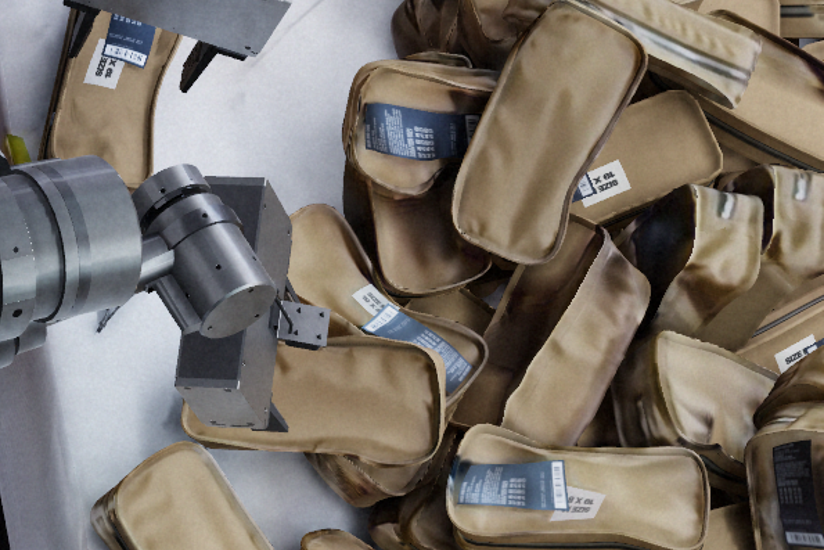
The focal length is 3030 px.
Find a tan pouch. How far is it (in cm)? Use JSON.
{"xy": [580, 74], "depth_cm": 218.8}
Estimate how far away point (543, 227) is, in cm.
221.5
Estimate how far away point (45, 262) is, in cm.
139.8
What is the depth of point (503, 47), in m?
2.305
